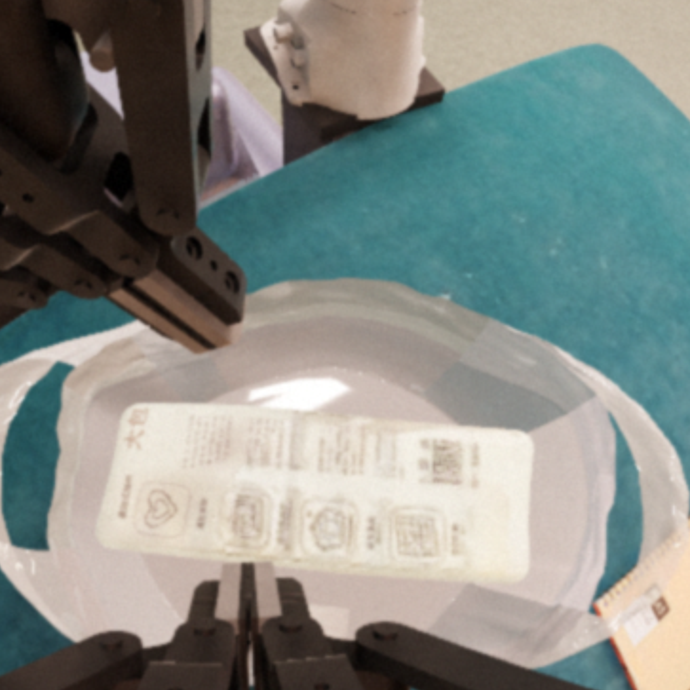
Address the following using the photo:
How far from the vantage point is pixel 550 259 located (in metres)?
0.61

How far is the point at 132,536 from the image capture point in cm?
32.1

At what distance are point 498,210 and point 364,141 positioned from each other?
6.67 inches

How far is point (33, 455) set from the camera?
1.585 feet

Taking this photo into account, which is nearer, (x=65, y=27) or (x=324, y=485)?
(x=65, y=27)

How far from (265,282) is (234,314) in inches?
16.56

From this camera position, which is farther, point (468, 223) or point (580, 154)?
point (580, 154)

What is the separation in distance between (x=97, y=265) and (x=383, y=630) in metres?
0.10

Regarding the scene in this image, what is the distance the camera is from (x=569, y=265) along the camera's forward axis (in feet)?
2.00

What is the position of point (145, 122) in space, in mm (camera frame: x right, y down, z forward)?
(-33, -40, 93)

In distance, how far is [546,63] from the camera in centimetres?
73.3

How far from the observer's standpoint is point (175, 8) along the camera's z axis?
0.244ft

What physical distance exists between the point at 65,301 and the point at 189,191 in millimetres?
503

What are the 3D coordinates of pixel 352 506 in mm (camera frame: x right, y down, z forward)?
(6, 97, 340)

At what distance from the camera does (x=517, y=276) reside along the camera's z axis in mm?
597

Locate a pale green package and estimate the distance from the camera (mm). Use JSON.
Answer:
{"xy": [440, 521], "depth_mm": 342}

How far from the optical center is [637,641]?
464 mm

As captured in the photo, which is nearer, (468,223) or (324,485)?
(324,485)
